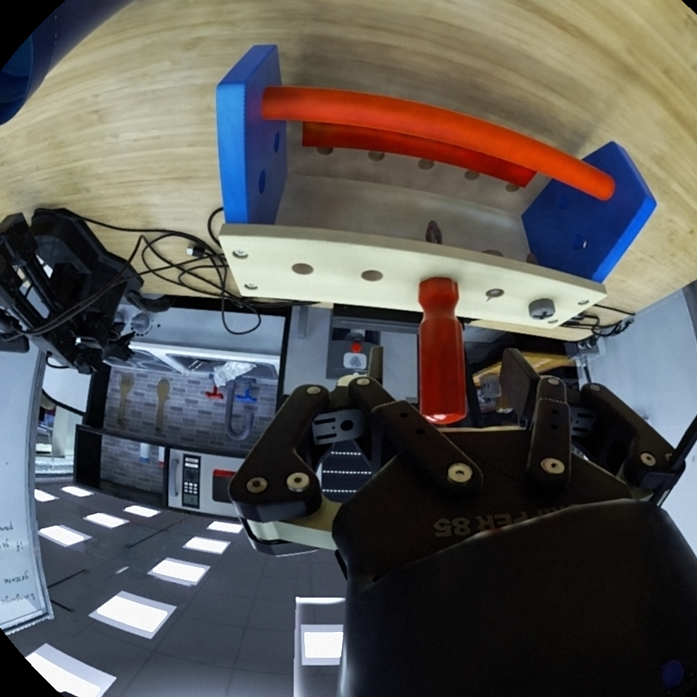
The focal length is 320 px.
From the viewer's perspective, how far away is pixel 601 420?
0.340ft

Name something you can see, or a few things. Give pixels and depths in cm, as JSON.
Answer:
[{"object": "black cables", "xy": [158, 256], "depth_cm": 36.4}, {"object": "red screwdriver", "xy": [443, 291], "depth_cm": 17.2}]

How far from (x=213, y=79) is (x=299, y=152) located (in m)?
0.092

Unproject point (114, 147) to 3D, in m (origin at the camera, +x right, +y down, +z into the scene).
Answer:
(-0.216, -0.179, 0.196)

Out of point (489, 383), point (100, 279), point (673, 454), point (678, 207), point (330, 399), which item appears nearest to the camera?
point (673, 454)

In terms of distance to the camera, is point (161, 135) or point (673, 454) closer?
point (673, 454)

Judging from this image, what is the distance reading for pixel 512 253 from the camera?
0.790ft

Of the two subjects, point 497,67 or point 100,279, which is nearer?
point 497,67

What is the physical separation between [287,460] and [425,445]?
0.121ft

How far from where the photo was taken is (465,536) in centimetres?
5.7

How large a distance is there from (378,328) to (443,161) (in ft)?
0.754

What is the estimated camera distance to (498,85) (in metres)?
0.147

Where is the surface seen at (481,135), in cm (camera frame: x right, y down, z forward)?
(6.7, -11.2, 13.2)

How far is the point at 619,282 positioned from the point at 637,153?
0.826 feet

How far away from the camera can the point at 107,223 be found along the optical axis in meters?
0.296

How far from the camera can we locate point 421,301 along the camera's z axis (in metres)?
0.181

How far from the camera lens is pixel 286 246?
157mm

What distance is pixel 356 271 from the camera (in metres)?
0.179
